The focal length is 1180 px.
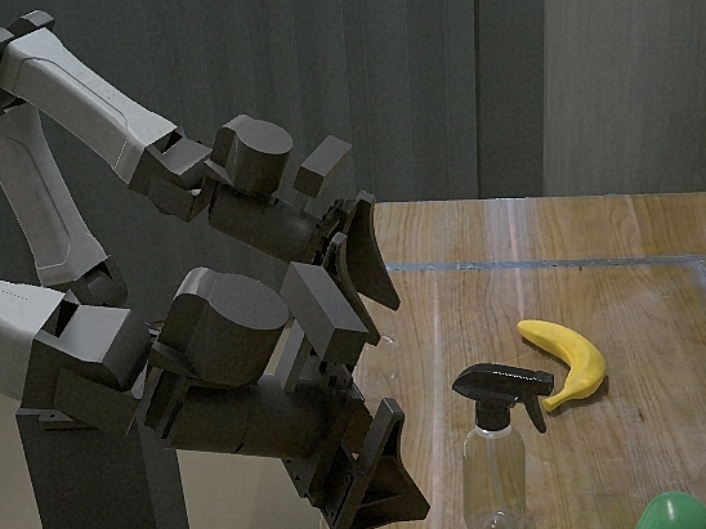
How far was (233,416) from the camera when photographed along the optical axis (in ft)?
2.527

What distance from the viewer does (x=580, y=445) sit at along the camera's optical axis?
1223 mm

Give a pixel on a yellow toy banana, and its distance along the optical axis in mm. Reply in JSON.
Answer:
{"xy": [585, 355], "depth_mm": 1317}

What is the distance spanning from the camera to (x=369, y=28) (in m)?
2.850

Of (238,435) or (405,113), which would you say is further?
(405,113)

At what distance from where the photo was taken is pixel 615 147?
3.000 m

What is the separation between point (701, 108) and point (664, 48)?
0.618 feet

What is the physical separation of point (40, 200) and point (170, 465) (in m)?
0.408

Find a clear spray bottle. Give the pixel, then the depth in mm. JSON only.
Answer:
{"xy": [485, 496], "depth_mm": 1067}

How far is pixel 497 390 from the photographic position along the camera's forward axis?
1.034 m

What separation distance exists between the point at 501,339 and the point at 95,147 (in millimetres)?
535

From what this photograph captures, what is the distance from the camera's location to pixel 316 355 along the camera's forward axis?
0.840 m

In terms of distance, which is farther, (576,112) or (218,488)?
(576,112)

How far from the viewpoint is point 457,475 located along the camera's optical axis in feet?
3.914

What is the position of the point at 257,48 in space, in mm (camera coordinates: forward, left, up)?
(2863, 232, 523)

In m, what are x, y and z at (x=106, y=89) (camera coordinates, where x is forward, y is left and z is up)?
(1.208, 0.252, 0.179)

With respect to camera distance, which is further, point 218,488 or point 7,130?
point 218,488

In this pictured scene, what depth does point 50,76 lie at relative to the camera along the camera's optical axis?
1.194 meters

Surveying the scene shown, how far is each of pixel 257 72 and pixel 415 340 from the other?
1.583 m
